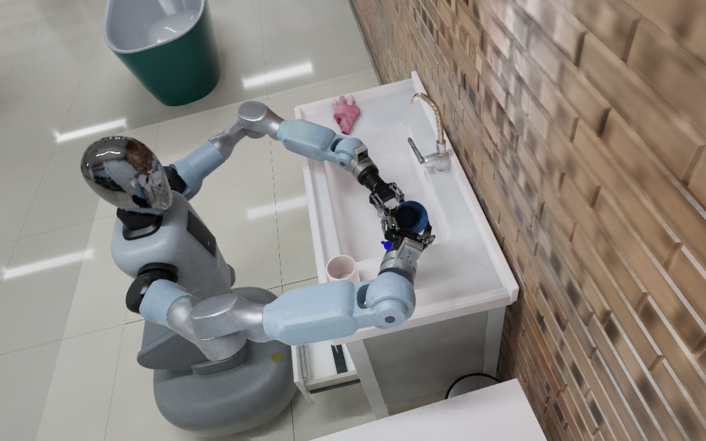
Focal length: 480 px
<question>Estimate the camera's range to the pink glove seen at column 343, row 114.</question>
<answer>5.9 feet</answer>
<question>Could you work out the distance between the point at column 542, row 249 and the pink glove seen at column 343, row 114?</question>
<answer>3.4 feet</answer>
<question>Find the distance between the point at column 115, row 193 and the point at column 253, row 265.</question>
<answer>4.4 feet</answer>
